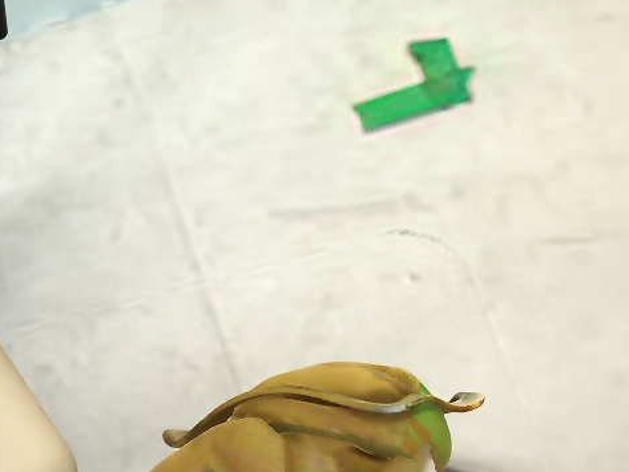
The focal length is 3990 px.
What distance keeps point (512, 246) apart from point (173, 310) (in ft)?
0.689

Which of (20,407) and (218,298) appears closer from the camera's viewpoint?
(20,407)

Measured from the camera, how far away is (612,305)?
2402mm

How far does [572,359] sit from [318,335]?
153mm

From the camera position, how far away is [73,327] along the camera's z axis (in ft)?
7.868

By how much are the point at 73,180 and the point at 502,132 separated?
0.873 ft

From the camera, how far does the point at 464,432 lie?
2.356 meters

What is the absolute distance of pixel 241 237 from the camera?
243.1 cm

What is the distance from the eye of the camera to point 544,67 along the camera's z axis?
2496mm

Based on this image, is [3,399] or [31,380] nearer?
[3,399]

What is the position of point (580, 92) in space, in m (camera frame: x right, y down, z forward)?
(0.166, -0.089, 2.486)

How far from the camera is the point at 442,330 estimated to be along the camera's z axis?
7.854 ft

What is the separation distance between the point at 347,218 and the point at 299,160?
52mm

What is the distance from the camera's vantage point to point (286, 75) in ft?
8.188

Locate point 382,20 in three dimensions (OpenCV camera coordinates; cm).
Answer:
(4.3, -13.6, 251.7)

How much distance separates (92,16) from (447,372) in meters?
0.342

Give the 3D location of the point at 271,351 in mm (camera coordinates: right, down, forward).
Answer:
(-25, 69, 2387)

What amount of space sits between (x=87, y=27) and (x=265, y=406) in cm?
45.5

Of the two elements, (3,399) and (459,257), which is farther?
(459,257)

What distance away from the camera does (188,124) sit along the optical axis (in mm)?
2477

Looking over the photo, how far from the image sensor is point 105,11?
2.524 meters
